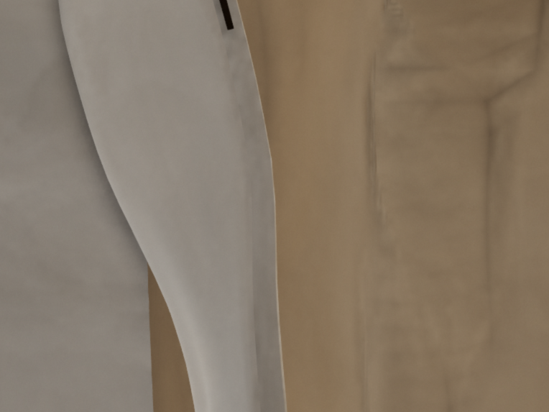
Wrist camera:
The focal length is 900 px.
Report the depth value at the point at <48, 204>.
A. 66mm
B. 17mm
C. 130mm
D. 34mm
C

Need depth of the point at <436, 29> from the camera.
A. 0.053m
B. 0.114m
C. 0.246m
B

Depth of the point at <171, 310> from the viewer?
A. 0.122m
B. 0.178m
A

